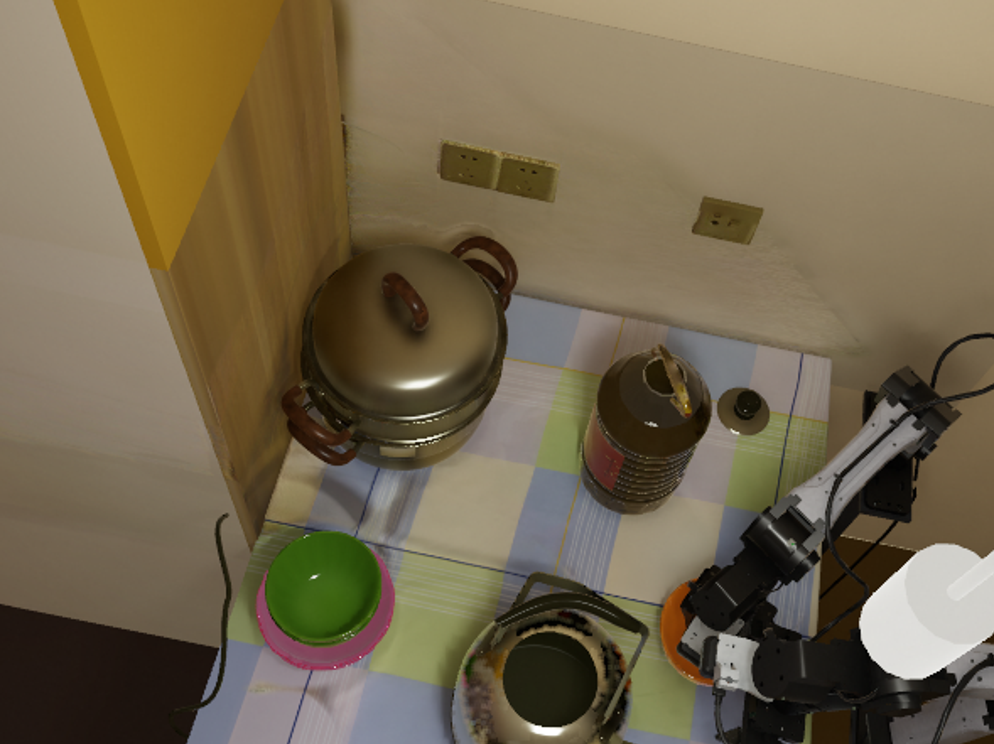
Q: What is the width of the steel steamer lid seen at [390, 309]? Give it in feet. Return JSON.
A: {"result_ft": 0.8}
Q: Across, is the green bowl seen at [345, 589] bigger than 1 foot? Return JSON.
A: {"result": false}
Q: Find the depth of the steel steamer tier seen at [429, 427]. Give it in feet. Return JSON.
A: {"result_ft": 5.3}
